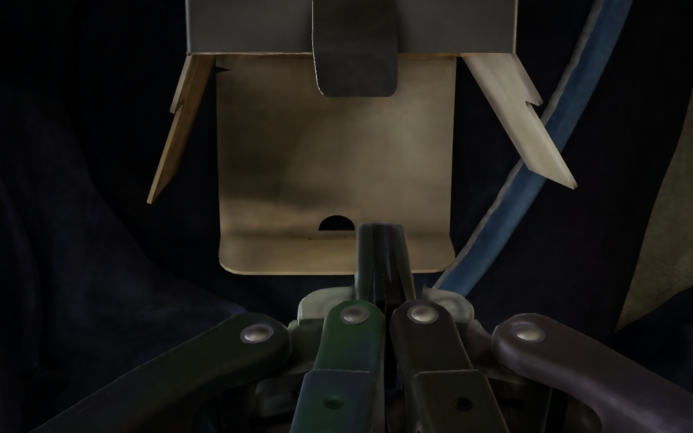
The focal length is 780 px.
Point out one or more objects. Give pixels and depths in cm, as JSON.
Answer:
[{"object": "long dark box", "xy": [382, 103], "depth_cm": 27.3}]

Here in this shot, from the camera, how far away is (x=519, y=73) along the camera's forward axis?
0.703 feet

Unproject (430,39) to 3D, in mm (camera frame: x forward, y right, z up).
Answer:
(205, 22, 47)

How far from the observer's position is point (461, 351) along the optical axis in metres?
0.136

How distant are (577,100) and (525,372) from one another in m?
0.199

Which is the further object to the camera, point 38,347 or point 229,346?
point 38,347

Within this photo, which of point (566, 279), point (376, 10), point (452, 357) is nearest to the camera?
point (452, 357)

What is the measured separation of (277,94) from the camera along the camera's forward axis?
0.269 m

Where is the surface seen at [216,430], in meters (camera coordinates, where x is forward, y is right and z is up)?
(0.147, -0.024, -0.040)

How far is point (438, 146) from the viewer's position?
278 millimetres

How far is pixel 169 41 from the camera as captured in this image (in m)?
0.257

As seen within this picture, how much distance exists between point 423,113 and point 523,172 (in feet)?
0.190

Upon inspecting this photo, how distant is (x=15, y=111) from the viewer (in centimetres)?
25.3

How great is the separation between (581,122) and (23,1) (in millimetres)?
213

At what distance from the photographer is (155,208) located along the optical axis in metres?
0.271

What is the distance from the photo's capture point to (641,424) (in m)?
0.122

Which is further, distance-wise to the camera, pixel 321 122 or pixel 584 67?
pixel 584 67

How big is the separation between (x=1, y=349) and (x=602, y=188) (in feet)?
0.801
